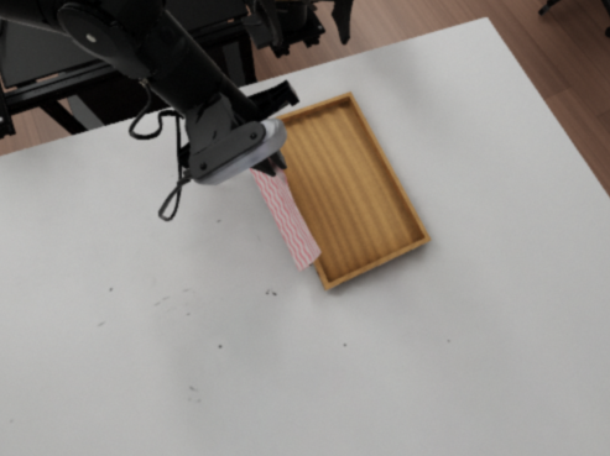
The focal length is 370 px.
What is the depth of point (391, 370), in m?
0.589
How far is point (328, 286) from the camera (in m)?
0.598
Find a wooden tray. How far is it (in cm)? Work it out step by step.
Position in the image: (374, 145)
Edges: (349, 96), (426, 239)
Size in pixels = sqrt((426 - 349)**2 + (239 - 96)**2) = 162 px
Real size ~ 30.5 cm
Depth = focal length * real size / size in pixels = 370 * 30.5 / 162 = 69.7 cm
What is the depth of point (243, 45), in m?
1.049
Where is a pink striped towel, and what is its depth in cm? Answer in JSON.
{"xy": [277, 192], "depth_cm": 57.5}
